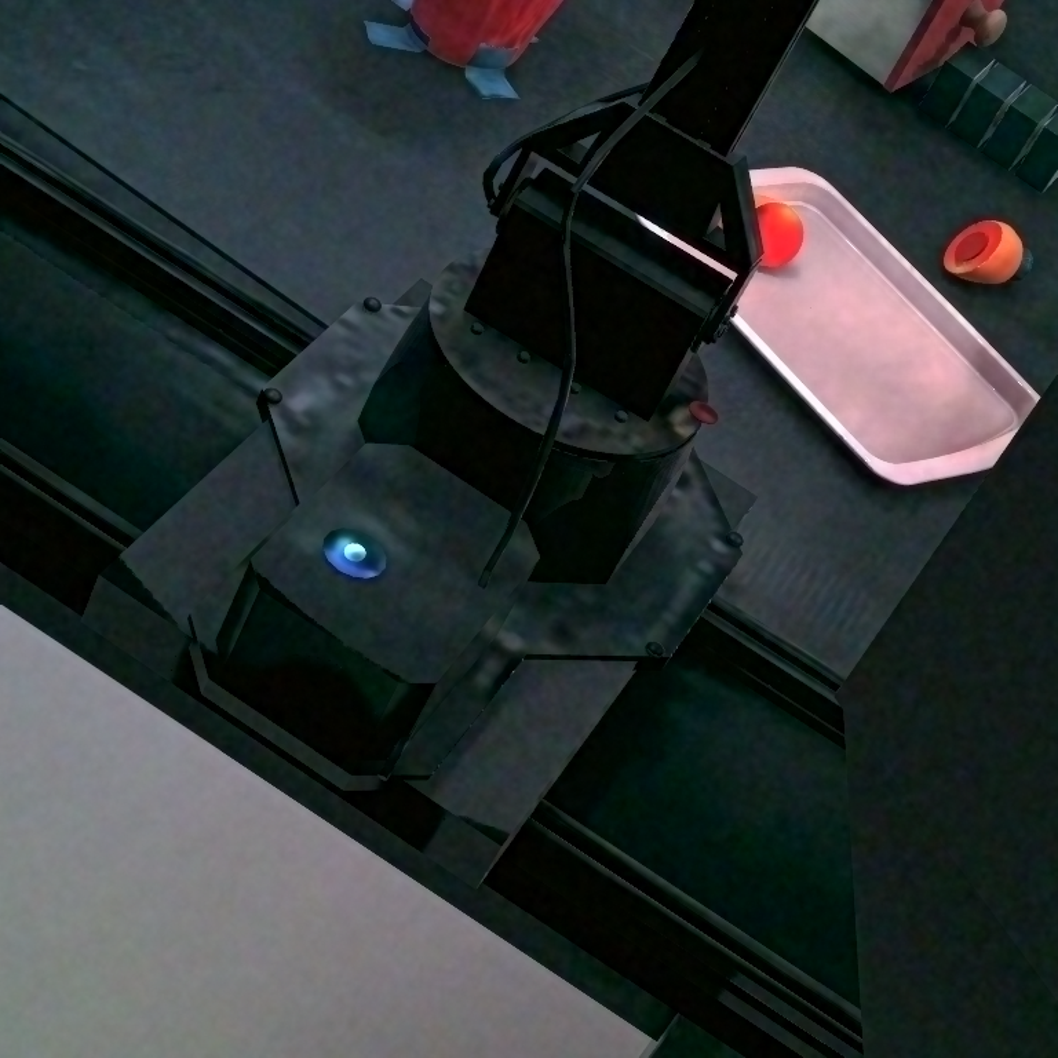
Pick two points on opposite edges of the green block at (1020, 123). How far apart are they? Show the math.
Physical span ~ 5.1 cm
Edges: (995, 162), (1042, 91)
Span in pixels = sqrt((1042 - 995)**2 + (162 - 91)**2) = 85 px
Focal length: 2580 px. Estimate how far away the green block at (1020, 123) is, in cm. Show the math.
Distance = focal length * physical span / span in pixels = 2580 * 5.1 / 85 = 154.8 cm
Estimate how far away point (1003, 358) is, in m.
1.374
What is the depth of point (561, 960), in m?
1.093
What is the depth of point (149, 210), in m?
1.212
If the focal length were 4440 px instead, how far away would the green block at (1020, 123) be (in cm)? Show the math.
Distance = focal length * physical span / span in pixels = 4440 * 5.1 / 85 = 266.4 cm
